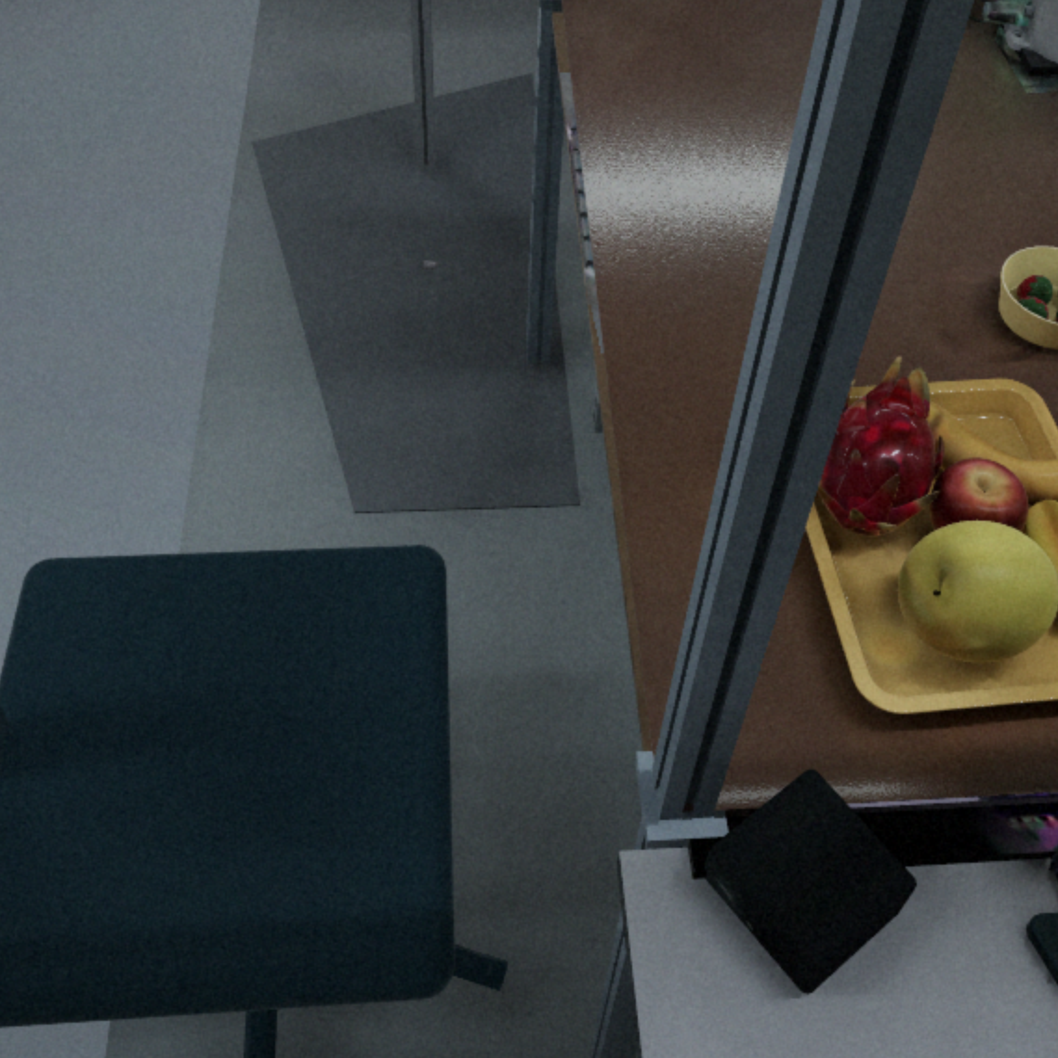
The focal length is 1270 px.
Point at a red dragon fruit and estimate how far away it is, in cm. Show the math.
Pixel: (886, 441)
Opposite edges: (863, 535), (917, 368)
Apparent size = sqrt((917 - 863)^2 + (535 - 368)^2) = 176 px
Real size: about 15.5 cm
Depth = focal length * real size / apparent size = 1270 * 15.5 / 176 = 111.8 cm
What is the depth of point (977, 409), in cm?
120.8
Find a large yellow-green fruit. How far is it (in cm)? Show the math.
Pixel: (982, 586)
Opposite edges: (978, 521), (978, 661)
Apparent size = 661 - 521 = 140 px
Real size: about 10.8 cm
Depth = focal length * real size / apparent size = 1270 * 10.8 / 140 = 98.0 cm
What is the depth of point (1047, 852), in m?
0.932
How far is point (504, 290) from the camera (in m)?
2.385
